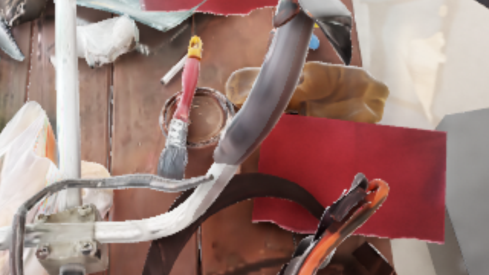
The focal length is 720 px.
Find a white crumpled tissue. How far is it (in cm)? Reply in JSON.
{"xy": [98, 48], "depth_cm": 91.9}
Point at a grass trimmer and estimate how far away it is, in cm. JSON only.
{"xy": [71, 236], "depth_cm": 69.4}
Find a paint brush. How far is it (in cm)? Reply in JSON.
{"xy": [171, 156], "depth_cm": 74.2}
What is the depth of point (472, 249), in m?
1.39
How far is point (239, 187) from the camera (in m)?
0.77
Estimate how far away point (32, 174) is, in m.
0.71
